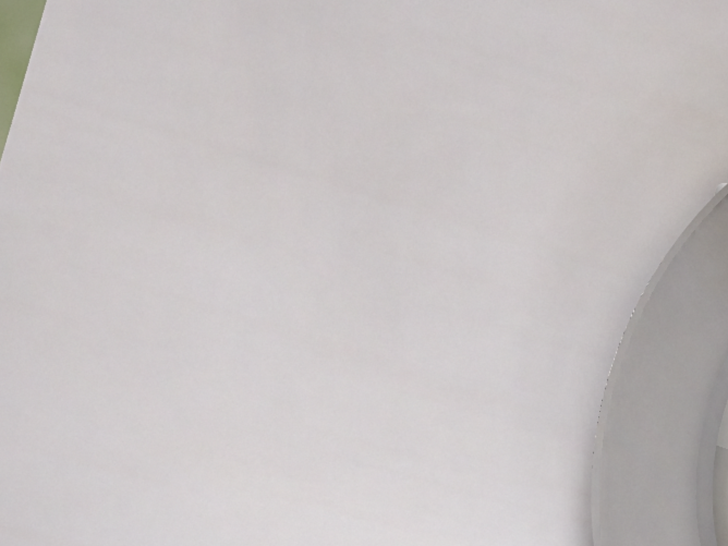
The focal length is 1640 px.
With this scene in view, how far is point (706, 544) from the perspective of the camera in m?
0.239

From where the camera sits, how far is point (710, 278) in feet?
0.778

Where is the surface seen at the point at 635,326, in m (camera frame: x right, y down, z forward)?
(0.039, 0.008, 0.236)

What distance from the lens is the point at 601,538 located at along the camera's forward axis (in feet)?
0.771

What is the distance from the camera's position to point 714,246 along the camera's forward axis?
23.7 centimetres

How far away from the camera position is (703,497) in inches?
9.37

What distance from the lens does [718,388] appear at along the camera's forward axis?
0.238m

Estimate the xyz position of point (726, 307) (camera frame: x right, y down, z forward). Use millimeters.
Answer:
(53, 5, 238)

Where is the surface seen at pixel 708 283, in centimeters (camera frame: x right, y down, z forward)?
(5.0, 0.2, 23.7)

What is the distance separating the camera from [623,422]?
0.236 m

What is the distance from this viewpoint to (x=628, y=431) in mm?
236

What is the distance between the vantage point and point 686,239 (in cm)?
23.5
